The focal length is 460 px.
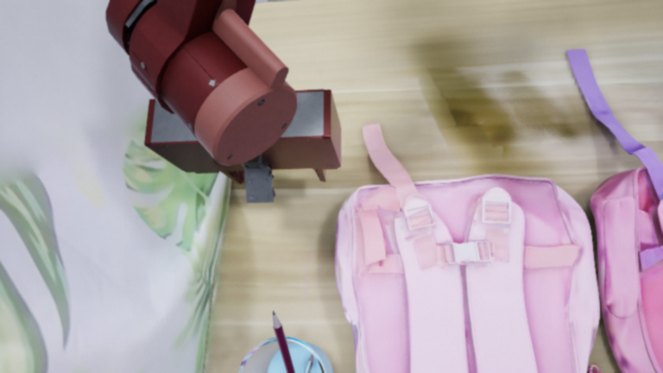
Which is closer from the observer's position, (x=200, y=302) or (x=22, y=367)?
(x=22, y=367)

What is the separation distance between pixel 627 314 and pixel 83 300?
1.642ft

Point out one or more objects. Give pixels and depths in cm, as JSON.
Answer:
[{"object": "pink backpack strap", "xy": [385, 168], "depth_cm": 58.3}, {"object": "dark magenta pencil", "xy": [285, 357], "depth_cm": 46.7}]

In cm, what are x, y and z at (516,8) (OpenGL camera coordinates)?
(26.3, 25.3, -66.0)

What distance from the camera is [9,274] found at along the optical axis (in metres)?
0.227

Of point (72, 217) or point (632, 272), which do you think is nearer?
point (72, 217)

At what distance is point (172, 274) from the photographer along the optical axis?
18.21 inches

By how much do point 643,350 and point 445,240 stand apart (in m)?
0.220

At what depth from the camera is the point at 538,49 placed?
2.089ft

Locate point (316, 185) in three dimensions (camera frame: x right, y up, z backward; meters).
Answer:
(-0.020, 0.002, -0.612)

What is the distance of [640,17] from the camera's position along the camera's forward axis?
24.99 inches

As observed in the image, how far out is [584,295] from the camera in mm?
496

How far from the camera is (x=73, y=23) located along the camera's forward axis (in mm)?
391

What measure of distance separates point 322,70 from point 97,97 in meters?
0.321

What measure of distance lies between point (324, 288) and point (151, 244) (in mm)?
217

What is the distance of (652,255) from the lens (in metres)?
0.487

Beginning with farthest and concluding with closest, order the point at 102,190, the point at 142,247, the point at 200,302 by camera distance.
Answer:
1. the point at 200,302
2. the point at 142,247
3. the point at 102,190

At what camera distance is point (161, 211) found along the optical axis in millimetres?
527
